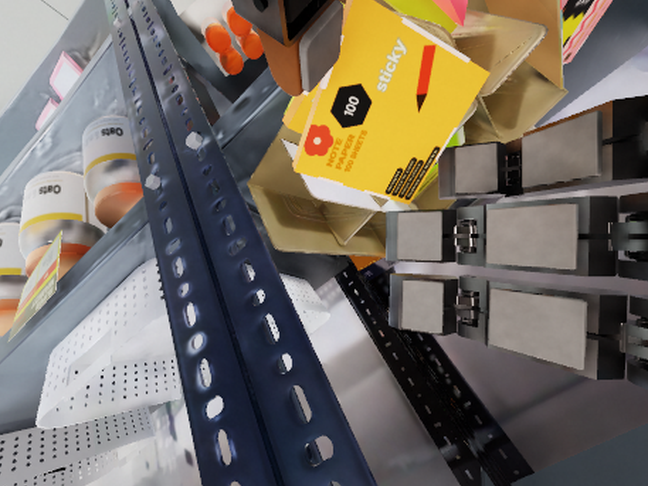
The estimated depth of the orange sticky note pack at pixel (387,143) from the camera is 0.146 meters.
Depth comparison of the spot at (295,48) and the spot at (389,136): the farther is the spot at (389,136).
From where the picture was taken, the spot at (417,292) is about 0.140 meters away.
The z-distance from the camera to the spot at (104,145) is 0.451 meters.
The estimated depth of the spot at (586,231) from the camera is 0.103 meters.
